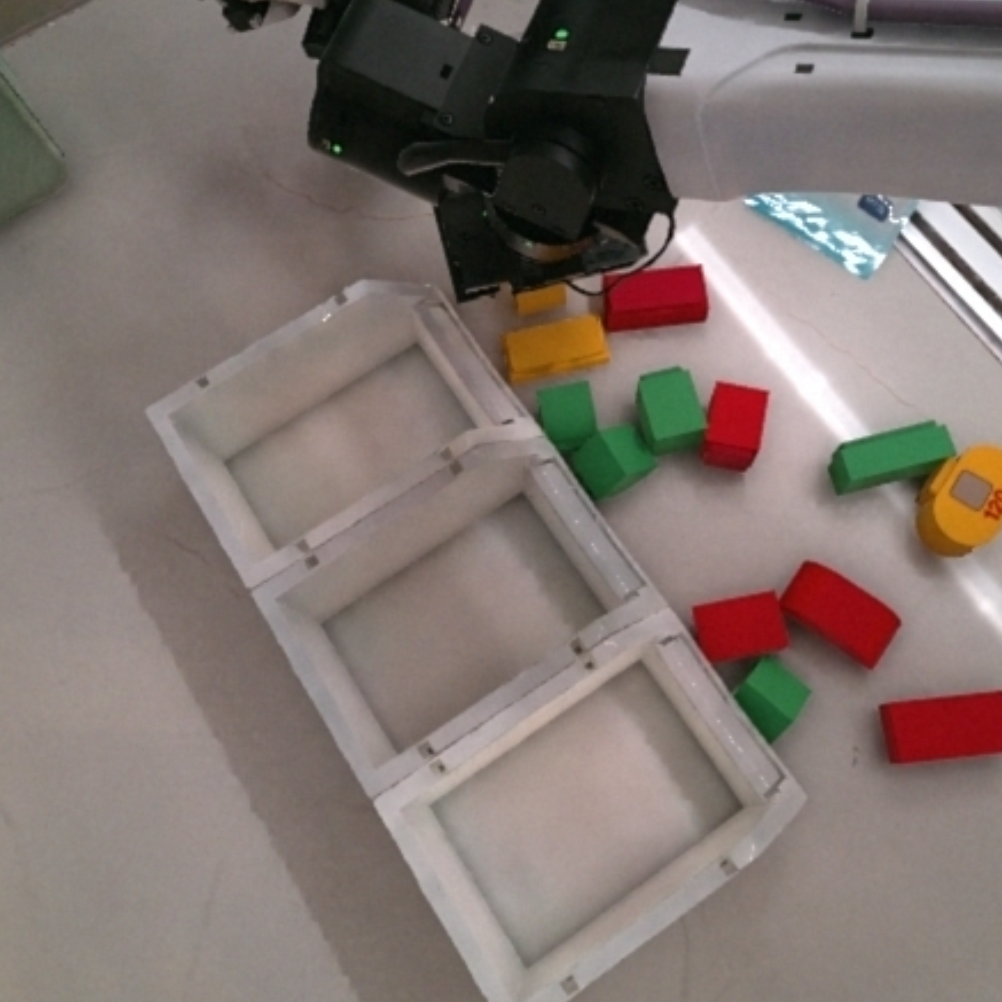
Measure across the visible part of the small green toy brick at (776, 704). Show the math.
Physical size ≈ 3.4 cm
Edge pixels: (745, 678), (795, 721)
Size in pixels = √((795 - 745)² + (721 - 678)²) = 66 px
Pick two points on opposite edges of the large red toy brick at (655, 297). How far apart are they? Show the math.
Physical size ≈ 6.4 cm
Edge pixels: (603, 304), (705, 292)
Size in pixels = √((705 - 603)² + (304 - 292)²) = 103 px
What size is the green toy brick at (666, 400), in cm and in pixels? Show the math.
Physical size ≈ 4.9 cm
Edge pixels: (658, 371), (681, 449)
Size in pixels = √((681 - 658)² + (449 - 371)²) = 81 px
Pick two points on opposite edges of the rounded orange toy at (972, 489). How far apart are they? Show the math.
Physical size ≈ 6.9 cm
Edge pixels: (935, 552), (998, 447)
Size in pixels = √((998 - 935)² + (552 - 447)²) = 122 px
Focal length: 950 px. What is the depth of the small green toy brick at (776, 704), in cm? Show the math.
Depth = focal length × physical size / size in pixels = 950 × 3.4 / 66 = 48.9 cm
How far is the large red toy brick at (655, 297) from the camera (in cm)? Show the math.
Depth = focal length × physical size / size in pixels = 950 × 6.4 / 103 = 59.0 cm
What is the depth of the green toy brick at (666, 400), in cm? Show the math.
Depth = focal length × physical size / size in pixels = 950 × 4.9 / 81 = 57.5 cm
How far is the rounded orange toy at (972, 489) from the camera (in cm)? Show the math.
Depth = focal length × physical size / size in pixels = 950 × 6.9 / 122 = 53.7 cm
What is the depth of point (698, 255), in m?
0.627
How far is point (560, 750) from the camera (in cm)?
53.1
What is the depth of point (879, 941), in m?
0.499
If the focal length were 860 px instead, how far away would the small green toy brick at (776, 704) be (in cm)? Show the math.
Depth = focal length × physical size / size in pixels = 860 × 3.4 / 66 = 44.3 cm
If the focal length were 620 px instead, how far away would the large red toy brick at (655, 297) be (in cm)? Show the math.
Depth = focal length × physical size / size in pixels = 620 × 6.4 / 103 = 38.5 cm
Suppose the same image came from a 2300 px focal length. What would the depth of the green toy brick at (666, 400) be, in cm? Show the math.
Depth = focal length × physical size / size in pixels = 2300 × 4.9 / 81 = 139.1 cm
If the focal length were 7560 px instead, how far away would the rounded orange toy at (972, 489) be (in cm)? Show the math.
Depth = focal length × physical size / size in pixels = 7560 × 6.9 / 122 = 427.6 cm
